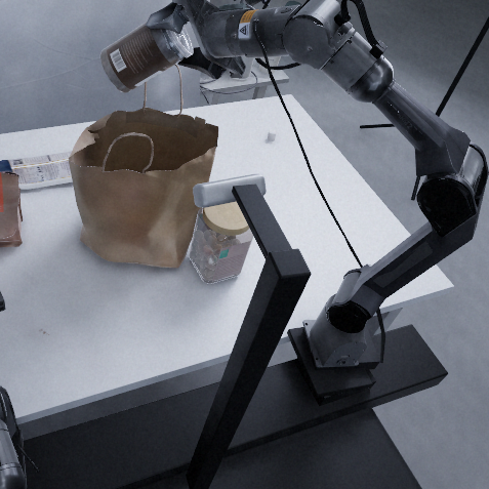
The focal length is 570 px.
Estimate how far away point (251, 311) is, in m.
0.549
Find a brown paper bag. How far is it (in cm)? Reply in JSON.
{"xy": [162, 153], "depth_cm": 112.8}
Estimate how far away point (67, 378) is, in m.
0.950
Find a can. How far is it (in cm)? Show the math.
Pixel: (121, 59)
Endpoints: (106, 75), (185, 28)
Size in the image = sqrt((185 - 106)^2 + (75 - 28)^2) = 92 px
Physical size ≈ 13.3 cm
Depth = focal length * physical size / size in the image = 570 * 13.3 / 92 = 82.4 cm
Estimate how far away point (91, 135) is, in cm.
101.2
